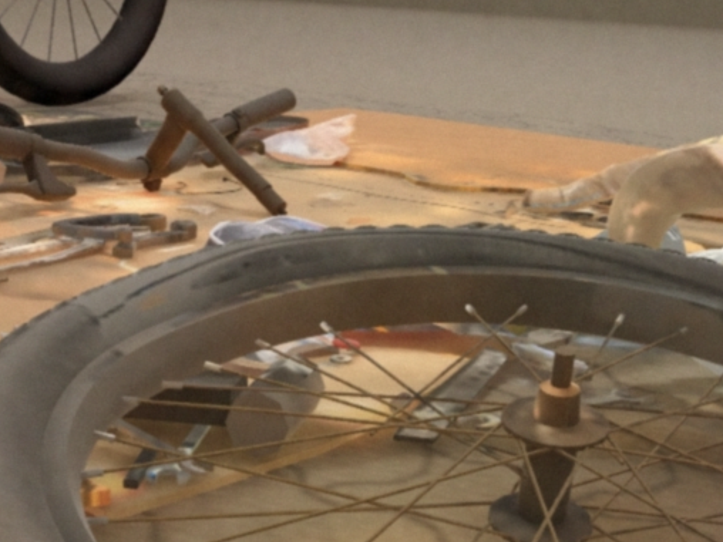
Order point (168, 478) and point (56, 372) by distance to the camera: which is closest?
Answer: Point (56, 372), by the look of it.
Order the silver pliers near (78, 242) and the crumpled plastic bag near (313, 145) by distance to the camera: which is closest?
Answer: The silver pliers are nearer.
Point (202, 262) is how far from the camera? [m]
Answer: The camera is 0.83 m from point (202, 262).
I need to know if point (63, 235) is closer than 0.76 m to the camera. Return a boolean.
Answer: false
Depth estimate for point (286, 426), please. [m]
Answer: Estimated at 0.83 m.
Estimate the distance between the camera and point (273, 94). [m]
Answer: Its depth is about 1.89 m.
How far away from the viewer does point (699, 231) sit? [m]
Answer: Around 1.65 m.
